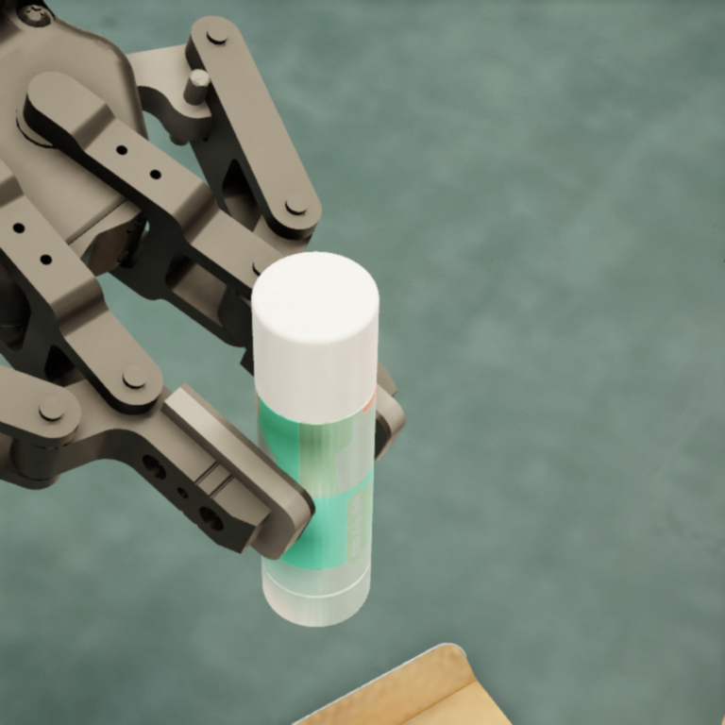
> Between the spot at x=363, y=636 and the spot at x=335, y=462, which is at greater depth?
spot at x=363, y=636
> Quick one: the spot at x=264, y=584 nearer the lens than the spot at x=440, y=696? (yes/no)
Yes
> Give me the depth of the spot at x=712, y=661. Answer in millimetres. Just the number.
633
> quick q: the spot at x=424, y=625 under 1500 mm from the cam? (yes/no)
Yes
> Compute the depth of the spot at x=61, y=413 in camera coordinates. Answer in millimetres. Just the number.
377
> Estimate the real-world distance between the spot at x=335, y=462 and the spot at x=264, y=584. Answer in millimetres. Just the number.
55
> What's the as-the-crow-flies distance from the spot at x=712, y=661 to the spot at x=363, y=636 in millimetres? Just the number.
116
